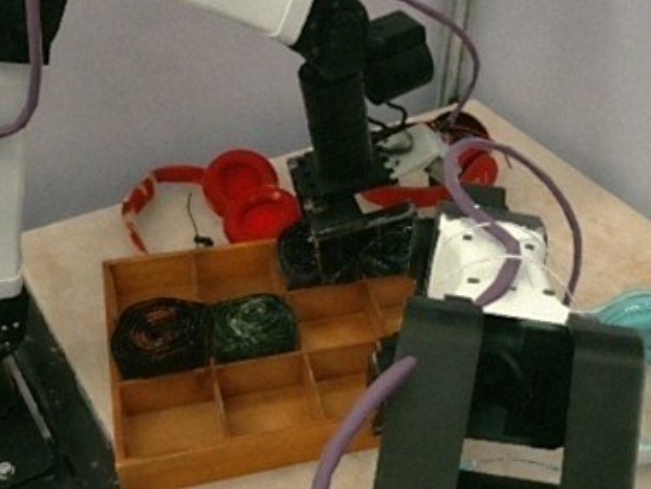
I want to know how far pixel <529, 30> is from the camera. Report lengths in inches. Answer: About 43.4 inches
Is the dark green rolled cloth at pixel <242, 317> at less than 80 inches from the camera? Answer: Yes
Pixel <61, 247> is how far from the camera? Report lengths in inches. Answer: About 37.2 inches
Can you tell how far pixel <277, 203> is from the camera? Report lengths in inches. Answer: About 36.6 inches
